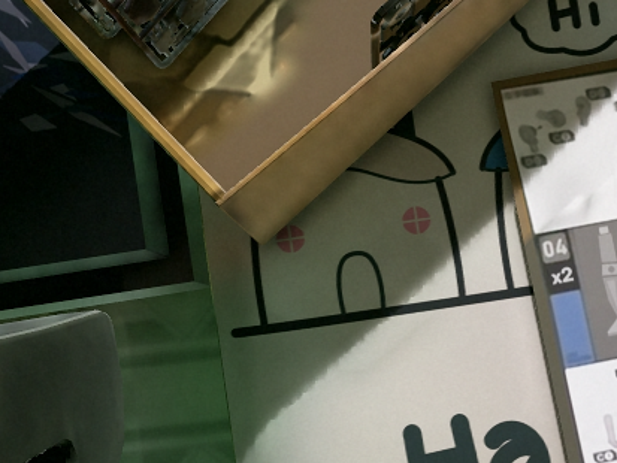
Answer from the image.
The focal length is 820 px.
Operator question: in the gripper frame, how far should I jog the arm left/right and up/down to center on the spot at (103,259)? 151 mm to the left, 143 mm down
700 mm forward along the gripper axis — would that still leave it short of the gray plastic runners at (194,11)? nope
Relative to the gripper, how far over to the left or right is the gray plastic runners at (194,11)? 80 mm to the left
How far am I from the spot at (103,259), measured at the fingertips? 412 mm
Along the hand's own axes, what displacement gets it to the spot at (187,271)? 113 mm to the left, 166 mm down, 391 mm forward
